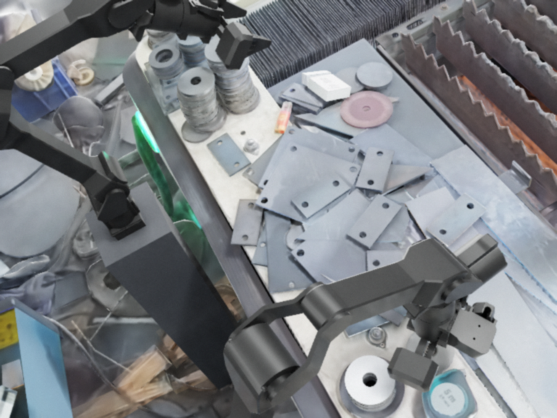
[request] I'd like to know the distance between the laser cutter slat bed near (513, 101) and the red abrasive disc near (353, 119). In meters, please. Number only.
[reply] 0.33
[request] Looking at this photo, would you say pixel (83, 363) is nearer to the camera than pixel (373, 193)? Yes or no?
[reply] no
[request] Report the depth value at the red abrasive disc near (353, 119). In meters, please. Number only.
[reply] 1.29
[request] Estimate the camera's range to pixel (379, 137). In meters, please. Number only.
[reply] 1.26
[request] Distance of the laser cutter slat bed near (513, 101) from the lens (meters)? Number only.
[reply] 1.30
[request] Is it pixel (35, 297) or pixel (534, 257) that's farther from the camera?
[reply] pixel (35, 297)
